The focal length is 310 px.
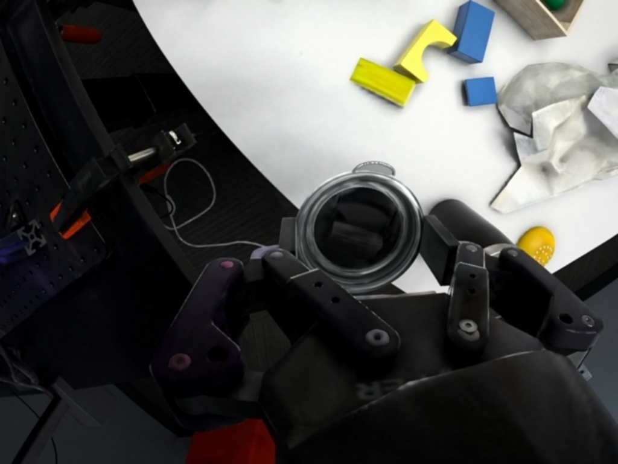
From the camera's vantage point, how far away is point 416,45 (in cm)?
24.7

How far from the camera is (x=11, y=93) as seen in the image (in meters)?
0.162

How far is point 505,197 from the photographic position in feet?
1.059

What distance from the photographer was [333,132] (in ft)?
1.045

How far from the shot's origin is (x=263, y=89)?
303mm

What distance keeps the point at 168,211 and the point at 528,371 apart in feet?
4.268

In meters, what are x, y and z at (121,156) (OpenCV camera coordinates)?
(-0.123, -0.049, 0.176)

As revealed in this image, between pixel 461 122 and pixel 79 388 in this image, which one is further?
pixel 79 388

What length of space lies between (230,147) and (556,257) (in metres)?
1.009

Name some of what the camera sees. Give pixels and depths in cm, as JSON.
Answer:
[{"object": "yellow block", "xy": [369, 80], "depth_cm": 28.4}, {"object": "small blue block", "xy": [477, 96], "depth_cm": 27.2}, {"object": "crumpled white sheet", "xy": [559, 105], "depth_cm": 21.9}]

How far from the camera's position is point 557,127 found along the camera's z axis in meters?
0.237

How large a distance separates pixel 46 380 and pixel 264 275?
559 millimetres

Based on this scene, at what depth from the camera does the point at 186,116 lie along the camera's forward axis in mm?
1020

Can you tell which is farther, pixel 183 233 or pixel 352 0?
pixel 183 233

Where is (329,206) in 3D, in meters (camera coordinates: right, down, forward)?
(0.011, -0.013, 0.165)

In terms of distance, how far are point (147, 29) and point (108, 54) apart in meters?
0.202

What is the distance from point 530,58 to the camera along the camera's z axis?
25.7 centimetres

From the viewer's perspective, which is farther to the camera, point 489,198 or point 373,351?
point 489,198
